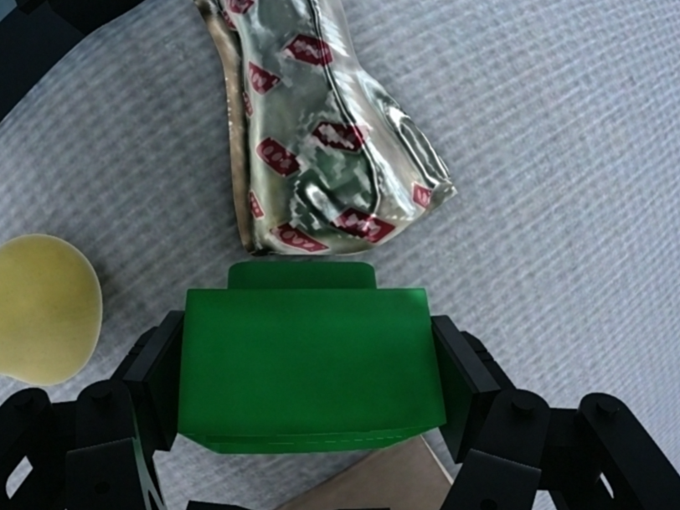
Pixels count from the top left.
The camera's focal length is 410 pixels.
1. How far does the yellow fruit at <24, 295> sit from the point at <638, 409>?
42.5 centimeters.
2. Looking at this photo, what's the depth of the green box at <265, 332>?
9.8 centimeters.
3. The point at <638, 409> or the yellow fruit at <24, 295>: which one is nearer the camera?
The yellow fruit at <24, 295>.
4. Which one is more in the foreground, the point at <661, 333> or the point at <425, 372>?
The point at <425, 372>.
